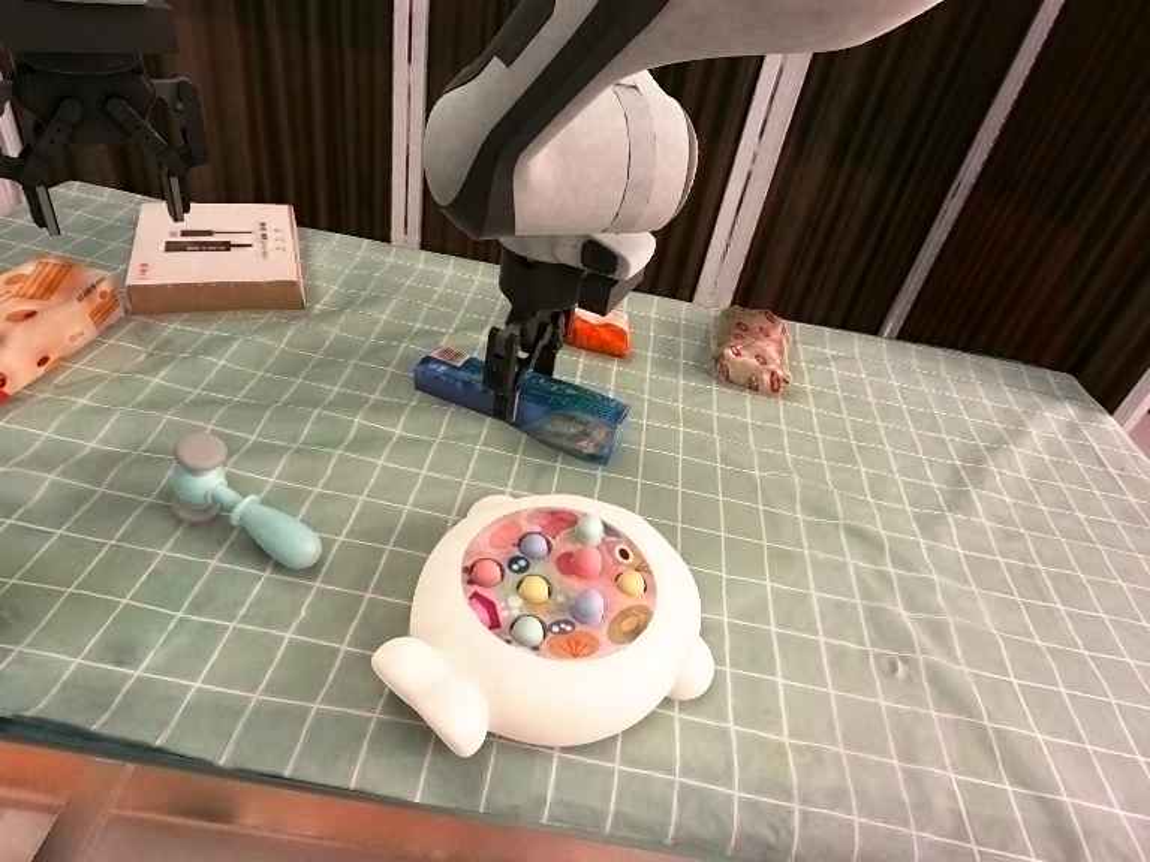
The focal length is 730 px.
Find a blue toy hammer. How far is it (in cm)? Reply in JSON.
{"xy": [202, 475], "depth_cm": 53.1}
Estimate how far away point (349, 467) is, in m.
0.635
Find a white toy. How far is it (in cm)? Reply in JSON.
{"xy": [569, 609], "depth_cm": 50.6}
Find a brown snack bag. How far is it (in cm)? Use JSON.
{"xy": [758, 365], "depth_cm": 82.2}
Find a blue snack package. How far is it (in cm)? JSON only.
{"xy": [556, 406], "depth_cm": 67.8}
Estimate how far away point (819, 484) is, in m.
0.725
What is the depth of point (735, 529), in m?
0.658
